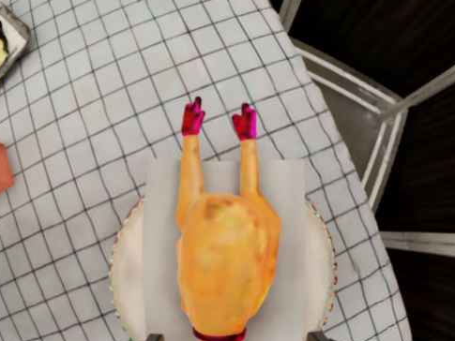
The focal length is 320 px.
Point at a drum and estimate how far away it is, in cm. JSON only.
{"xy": [128, 267], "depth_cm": 26.5}
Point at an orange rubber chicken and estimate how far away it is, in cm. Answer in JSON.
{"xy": [235, 242], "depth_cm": 20.2}
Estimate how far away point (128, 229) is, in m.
0.27
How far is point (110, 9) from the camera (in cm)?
42.1
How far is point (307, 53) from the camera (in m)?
1.02
